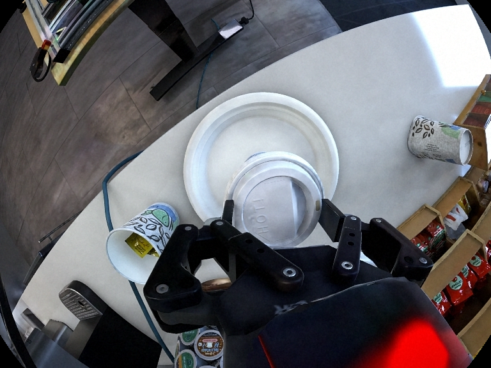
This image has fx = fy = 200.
- Is the cable located at (x=112, y=172) right of the gripper or left of it? Tell me briefly.
- Going by the photo, left.
- Would the hand remain short of the surface at (x=213, y=148) following a 16 centimeters forward move along its axis? Answer yes or no.
- No.
- Compute the x-y correction (gripper frame, no approach) needed to point the gripper at the white sachet located at (x=454, y=220). [centimetres] Tell me briefly.
- Adjust 42.5 centimeters right and 8.1 centimeters down.
- How far is the white sachet located at (x=454, y=220) in front of your fingers, counting only the gripper's forward direction in centimetres? Tell me briefly.
- 4.3 centimeters from the fingertips.
- In the eye-in-hand camera, how far vertically is the surface at (x=213, y=148) from the gripper's approach line in centimetres? Tell me briefly.
- Looks like 3.4 centimeters up.
